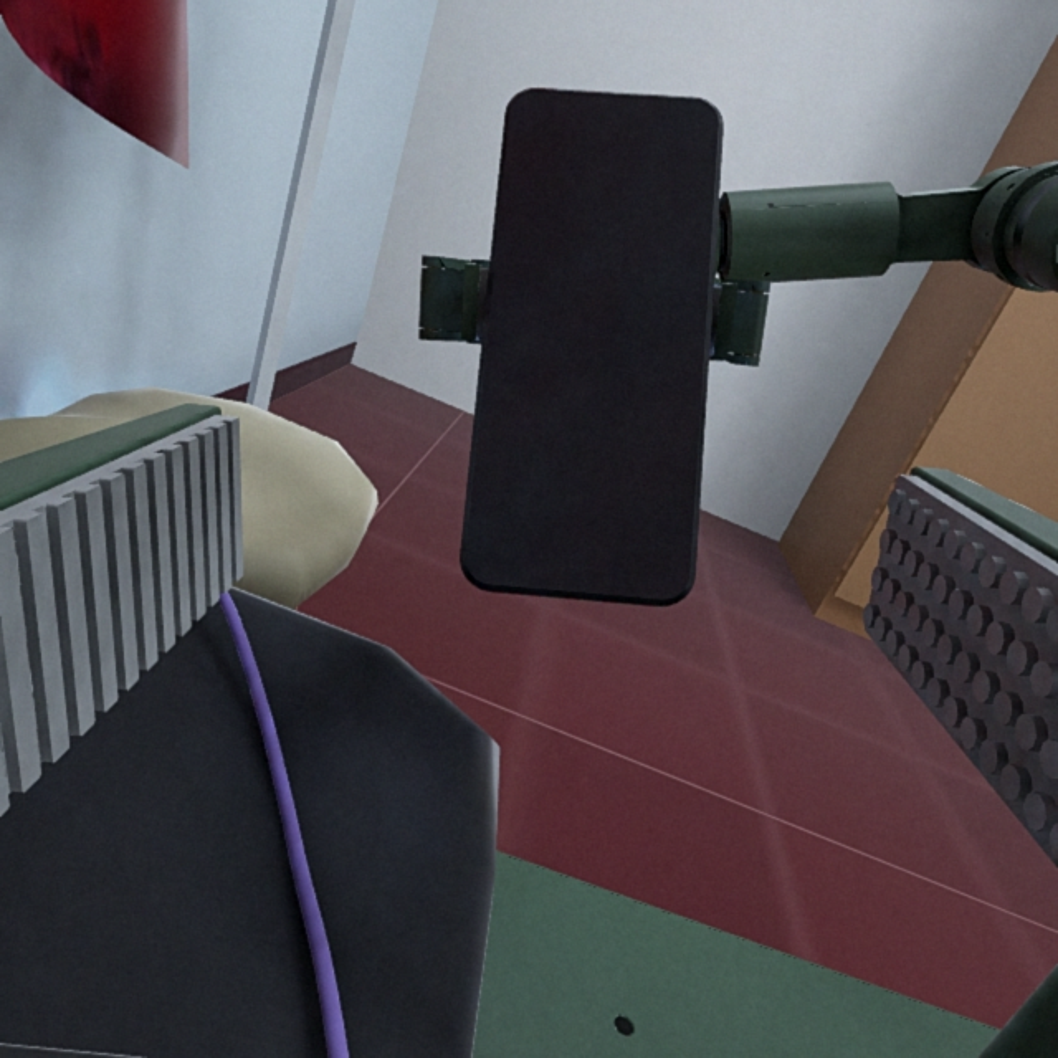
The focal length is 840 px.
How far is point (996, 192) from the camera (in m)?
0.54
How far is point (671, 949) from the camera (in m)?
0.52
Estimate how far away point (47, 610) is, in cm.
6.8
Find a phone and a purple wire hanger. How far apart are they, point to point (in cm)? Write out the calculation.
Phone: at (600, 293), depth: about 25.8 cm
Purple wire hanger: at (316, 943), depth: about 26.3 cm
Offset in the image plane: about 22.1 cm
Depth offset = 26.3 - 25.8 = 0.5 cm
Distance = sqrt(offset in the image plane^2 + depth offset^2) = sqrt(22.1^2 + 0.5^2) = 22.1 cm
